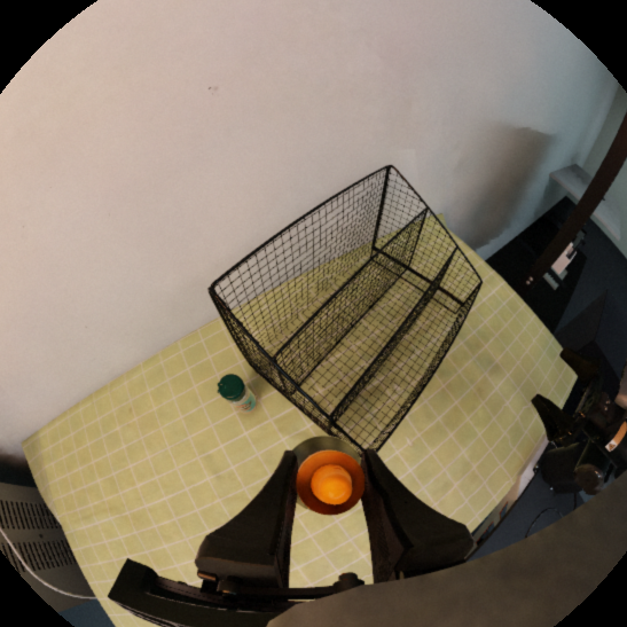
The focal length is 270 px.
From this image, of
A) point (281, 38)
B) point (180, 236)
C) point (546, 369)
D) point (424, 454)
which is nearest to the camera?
point (281, 38)

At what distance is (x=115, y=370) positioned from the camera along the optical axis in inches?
16.59

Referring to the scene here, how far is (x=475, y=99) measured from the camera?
1.285 feet

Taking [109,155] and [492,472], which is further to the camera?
[492,472]

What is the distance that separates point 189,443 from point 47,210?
40.1cm

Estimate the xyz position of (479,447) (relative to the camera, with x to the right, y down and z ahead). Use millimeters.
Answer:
(294, 234, 366)

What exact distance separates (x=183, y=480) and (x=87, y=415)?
267mm

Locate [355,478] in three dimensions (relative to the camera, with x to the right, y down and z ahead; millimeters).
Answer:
(18, 71, 98)

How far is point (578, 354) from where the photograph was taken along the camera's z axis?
264 millimetres

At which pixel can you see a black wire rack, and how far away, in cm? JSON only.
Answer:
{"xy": [245, 331], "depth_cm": 25.1}

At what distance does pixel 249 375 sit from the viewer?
446mm

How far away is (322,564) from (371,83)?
0.72 metres

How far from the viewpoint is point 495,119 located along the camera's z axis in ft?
1.58

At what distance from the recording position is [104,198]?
0.22 m

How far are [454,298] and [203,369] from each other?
49.8 cm

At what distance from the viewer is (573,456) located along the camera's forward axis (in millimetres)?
242

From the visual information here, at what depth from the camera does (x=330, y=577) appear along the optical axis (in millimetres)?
264

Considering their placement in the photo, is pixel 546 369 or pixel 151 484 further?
pixel 546 369
